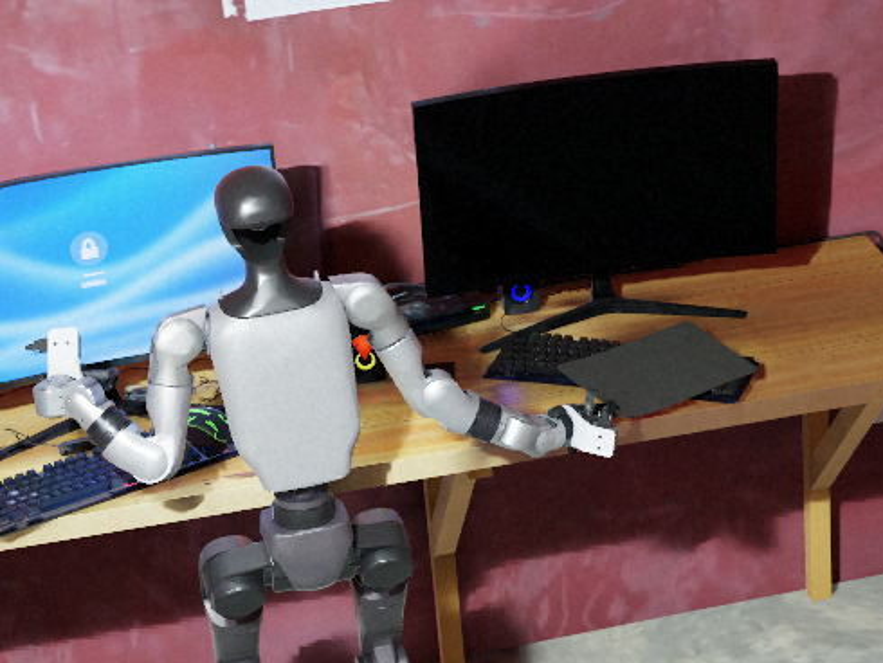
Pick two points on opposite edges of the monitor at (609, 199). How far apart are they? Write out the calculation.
Physical span: about 61.2 cm
Endpoints: (420, 215), (776, 185)
Span in the image = sqrt((776 - 420)^2 + (215 - 185)^2) = 357 px
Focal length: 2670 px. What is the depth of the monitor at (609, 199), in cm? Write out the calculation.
Distance from the camera = focal length * physical span / span in the image = 2670 * 61.2 / 357 = 457.7 cm
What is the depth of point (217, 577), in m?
4.07
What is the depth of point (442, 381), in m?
4.04
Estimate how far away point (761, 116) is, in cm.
447.2
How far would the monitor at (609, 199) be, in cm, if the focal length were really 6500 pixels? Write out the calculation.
Distance from the camera = focal length * physical span / span in the image = 6500 * 61.2 / 357 = 1114.3 cm
